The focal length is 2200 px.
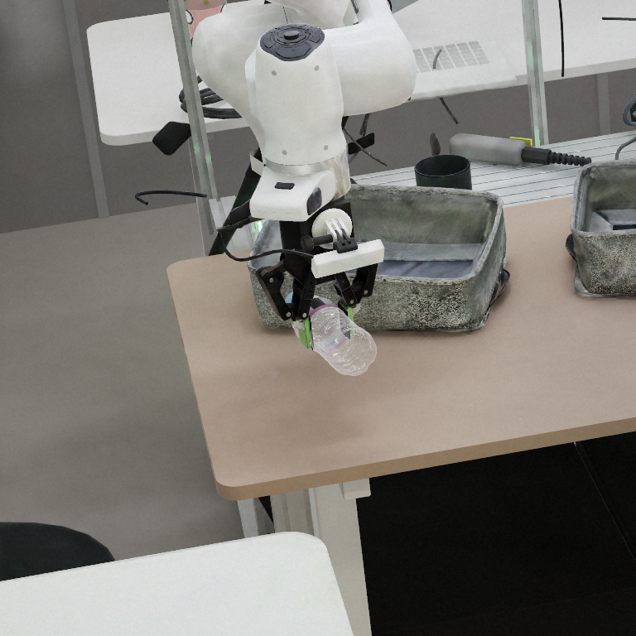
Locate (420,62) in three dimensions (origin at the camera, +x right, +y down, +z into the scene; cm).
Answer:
(16.3, -40.8, 350.4)

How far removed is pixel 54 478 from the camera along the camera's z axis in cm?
420.3

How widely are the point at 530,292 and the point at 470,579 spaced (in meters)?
0.71

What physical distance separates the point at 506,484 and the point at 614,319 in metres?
0.93

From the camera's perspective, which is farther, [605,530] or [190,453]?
[190,453]

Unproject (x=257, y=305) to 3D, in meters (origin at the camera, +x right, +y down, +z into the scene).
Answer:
(-0.072, -0.015, 2.642)

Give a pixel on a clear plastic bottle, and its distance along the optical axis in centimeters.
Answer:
(333,339), 237.0 centimeters

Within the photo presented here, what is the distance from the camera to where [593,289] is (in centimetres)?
263.3

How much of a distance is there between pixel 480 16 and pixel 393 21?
1.35 meters

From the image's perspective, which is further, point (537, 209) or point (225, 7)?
point (225, 7)

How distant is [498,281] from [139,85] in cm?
108.2

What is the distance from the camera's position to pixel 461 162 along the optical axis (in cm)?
318.7

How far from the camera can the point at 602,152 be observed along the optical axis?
3390 mm

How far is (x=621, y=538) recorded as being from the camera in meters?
3.30

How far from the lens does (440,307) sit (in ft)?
8.46

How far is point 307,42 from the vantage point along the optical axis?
2274mm

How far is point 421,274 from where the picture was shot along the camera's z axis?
2741 millimetres

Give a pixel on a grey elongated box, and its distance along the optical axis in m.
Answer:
(469, 149), 3.401 m

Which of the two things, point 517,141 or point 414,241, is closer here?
point 414,241
